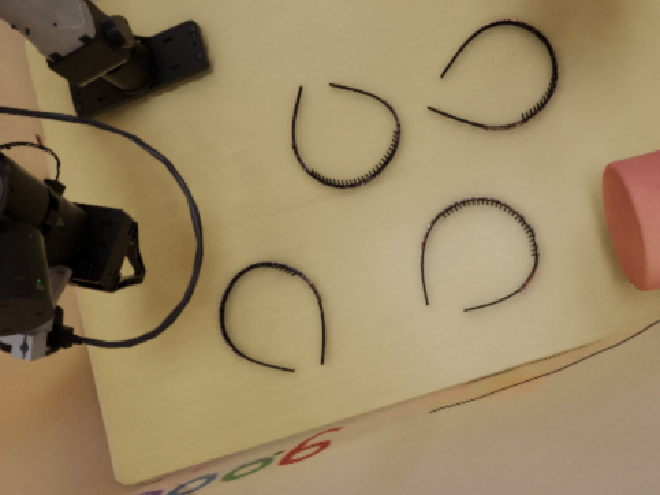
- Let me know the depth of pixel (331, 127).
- 73.8 cm.
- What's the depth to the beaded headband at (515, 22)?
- 68.1 cm.
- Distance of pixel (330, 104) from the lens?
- 74.2 cm.
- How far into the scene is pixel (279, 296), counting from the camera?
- 73.2 cm.
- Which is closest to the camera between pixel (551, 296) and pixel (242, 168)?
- Pixel (551, 296).
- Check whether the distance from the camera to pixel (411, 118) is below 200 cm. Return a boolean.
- True
